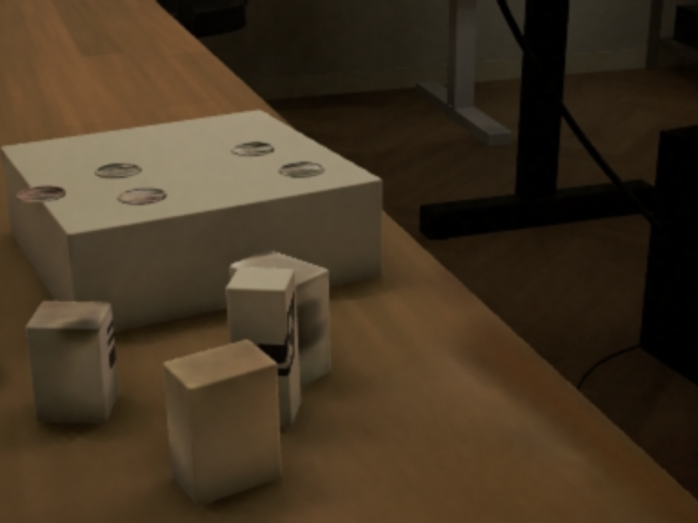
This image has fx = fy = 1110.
Identify whichever of the spot at pixel column 558, row 269 and the white block at column 242, row 449 lies farther from the camera. Answer in a sentence.
Of the pair the spot at pixel column 558, row 269 and the white block at column 242, row 449, the one farther out is the spot at pixel column 558, row 269.

Is the spot at pixel column 217, row 371 more in the foreground than the spot at pixel column 235, row 0?
Yep.

Now find how far the spot at pixel column 420, row 198 is from the white block at column 242, row 449. I need it in centimeters. A rough figure will do. Answer in a sentence.
Between the white block at column 242, row 449 and the spot at pixel column 420, row 198, the distance is 235 cm.

distance from camera to the spot at pixel column 420, row 198 (centimeters)? A rough figure will do. Answer in a sentence.
From where the picture was taken, the spot at pixel column 420, row 198 is about 274 cm away.

